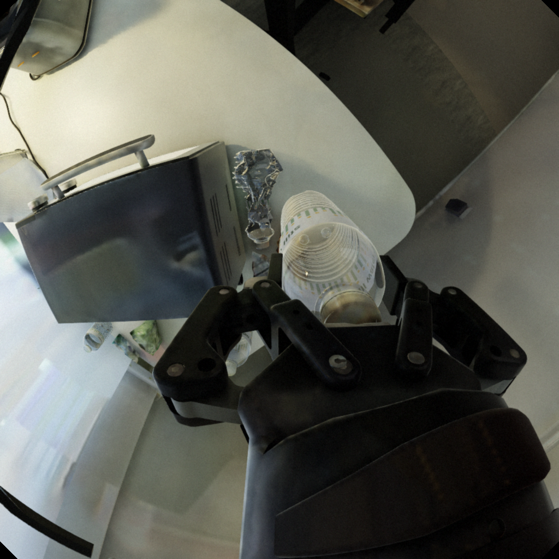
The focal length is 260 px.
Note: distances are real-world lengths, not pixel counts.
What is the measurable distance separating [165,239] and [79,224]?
14.1 cm

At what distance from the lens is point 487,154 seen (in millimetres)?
969

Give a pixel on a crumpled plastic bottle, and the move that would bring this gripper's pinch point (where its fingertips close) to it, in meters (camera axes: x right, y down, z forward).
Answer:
(253, 171), offset (-0.073, -0.160, 0.221)

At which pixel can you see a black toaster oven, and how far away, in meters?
[129, 233], 0.292 meters

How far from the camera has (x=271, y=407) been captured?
0.216ft

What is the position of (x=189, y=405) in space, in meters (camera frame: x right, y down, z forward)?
(-0.029, 0.041, 0.075)

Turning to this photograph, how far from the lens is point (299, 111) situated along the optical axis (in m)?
0.392

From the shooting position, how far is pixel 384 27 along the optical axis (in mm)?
459

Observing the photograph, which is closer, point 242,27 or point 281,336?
point 281,336

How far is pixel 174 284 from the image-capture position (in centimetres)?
32.2

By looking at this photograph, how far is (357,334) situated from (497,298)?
2.610 feet

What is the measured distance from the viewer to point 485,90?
0.836m

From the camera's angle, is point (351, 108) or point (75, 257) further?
point (351, 108)

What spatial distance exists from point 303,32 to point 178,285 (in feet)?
4.034

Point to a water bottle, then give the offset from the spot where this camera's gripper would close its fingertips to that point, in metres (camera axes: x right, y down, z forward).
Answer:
(93, 336), offset (-0.503, 0.154, 0.371)

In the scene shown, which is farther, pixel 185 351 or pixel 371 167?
pixel 371 167

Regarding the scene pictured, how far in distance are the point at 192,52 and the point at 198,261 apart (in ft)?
1.291

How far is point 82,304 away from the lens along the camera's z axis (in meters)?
0.345

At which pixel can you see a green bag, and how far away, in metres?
(150, 335), 0.579 metres

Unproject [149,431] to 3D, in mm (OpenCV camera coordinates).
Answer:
(-404, 474, 659)

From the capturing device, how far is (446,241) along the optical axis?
0.925m
